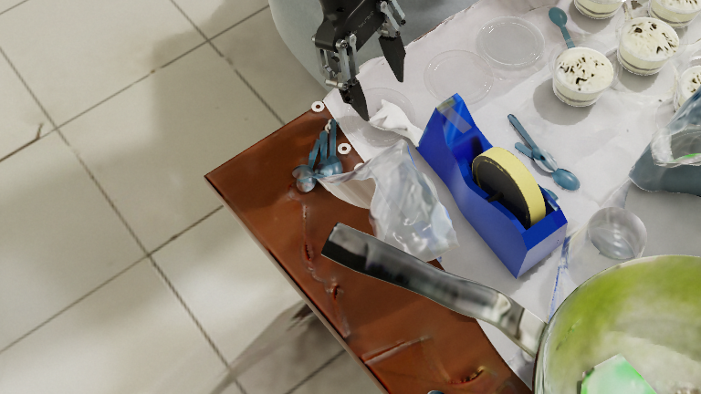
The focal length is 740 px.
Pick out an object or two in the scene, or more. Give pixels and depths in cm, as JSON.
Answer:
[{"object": "open dessert cup", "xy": [588, 64], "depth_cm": 82.0}, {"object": "clear plastic bag", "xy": [402, 206], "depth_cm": 71.9}, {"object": "white tissue", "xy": [396, 120], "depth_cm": 80.9}, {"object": "blue tape dispenser", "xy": [451, 158], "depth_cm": 75.5}]

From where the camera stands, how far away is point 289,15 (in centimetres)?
125.5

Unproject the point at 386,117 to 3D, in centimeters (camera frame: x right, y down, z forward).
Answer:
(3.9, -8.7, 81.2)

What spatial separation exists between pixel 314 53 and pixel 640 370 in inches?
30.40

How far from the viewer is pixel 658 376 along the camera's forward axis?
0.68 meters

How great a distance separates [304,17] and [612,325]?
0.74 metres

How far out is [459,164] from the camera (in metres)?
0.74

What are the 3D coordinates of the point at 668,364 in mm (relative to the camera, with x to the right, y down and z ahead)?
(293, 155, 687)

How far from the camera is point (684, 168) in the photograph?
75.7 centimetres

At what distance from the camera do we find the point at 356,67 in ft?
2.36

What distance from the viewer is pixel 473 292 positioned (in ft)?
2.08

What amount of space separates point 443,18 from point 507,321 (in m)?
0.64

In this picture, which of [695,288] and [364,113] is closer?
[695,288]

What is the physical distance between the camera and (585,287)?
65.1 cm

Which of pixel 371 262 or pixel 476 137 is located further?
pixel 476 137

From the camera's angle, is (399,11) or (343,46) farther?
(399,11)

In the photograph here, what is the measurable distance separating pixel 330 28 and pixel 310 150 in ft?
0.54

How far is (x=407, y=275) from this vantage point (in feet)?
2.09
